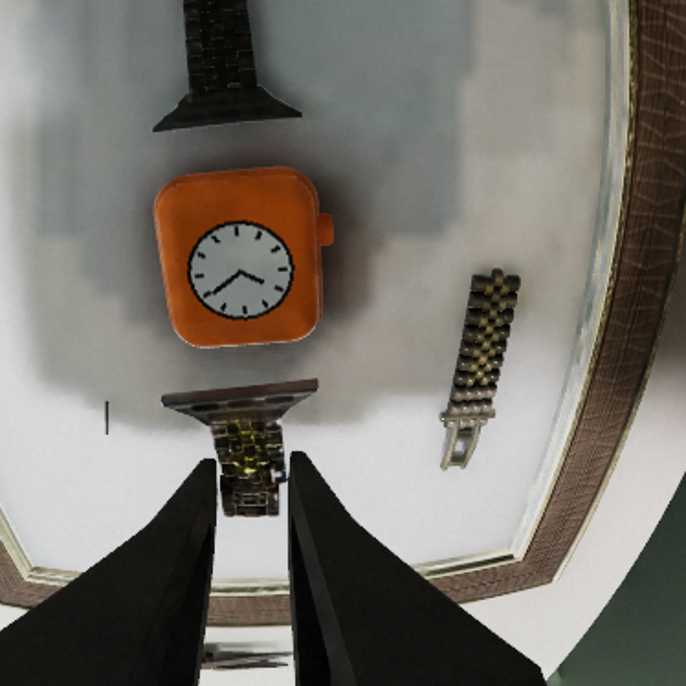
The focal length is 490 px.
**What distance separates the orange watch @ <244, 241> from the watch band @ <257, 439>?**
0.04 m.

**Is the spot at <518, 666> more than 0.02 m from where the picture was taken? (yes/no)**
Yes.

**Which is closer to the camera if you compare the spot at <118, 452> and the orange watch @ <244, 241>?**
The orange watch @ <244, 241>.

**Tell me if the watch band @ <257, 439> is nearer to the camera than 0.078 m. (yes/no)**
No.

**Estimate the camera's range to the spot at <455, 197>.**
0.11 m.

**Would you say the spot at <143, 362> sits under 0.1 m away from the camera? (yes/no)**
No.

